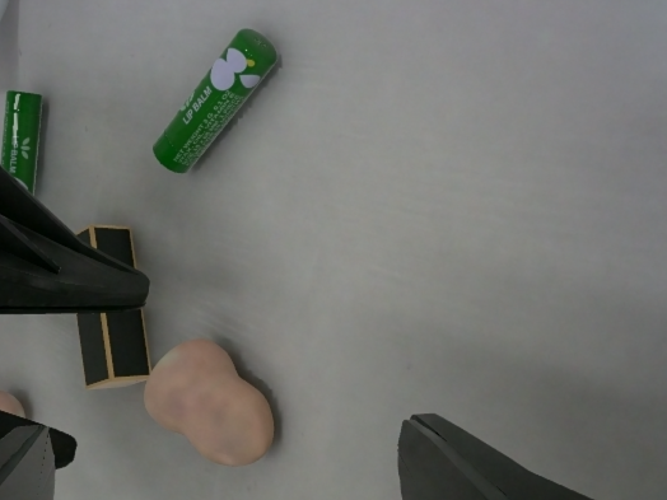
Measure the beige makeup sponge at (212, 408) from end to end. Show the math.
Actual size ≈ 5.6 cm
Endpoints: (161, 357), (262, 458)
Size in pixels = √((262 − 161)² + (458 − 357)²) = 143 px
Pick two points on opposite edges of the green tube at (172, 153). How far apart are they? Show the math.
Actual size ≈ 1.9 cm
Endpoints: (155, 141), (191, 167)
Size in pixels = √((191 − 155)² + (167 − 141)²) = 44 px
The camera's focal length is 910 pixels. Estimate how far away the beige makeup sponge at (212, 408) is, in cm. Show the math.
Distance = focal length × actual size / size in pixels = 910 × 5.6 / 143 = 35.6 cm
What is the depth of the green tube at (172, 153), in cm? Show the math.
Distance = focal length × actual size / size in pixels = 910 × 1.9 / 44 = 39.3 cm
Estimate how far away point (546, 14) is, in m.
0.28
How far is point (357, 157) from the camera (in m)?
0.33
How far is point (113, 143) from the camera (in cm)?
44.8
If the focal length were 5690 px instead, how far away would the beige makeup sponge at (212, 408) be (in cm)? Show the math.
Distance = focal length × actual size / size in pixels = 5690 × 5.6 / 143 = 222.8 cm
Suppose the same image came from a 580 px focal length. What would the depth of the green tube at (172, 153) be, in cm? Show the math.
Distance = focal length × actual size / size in pixels = 580 × 1.9 / 44 = 25.0 cm
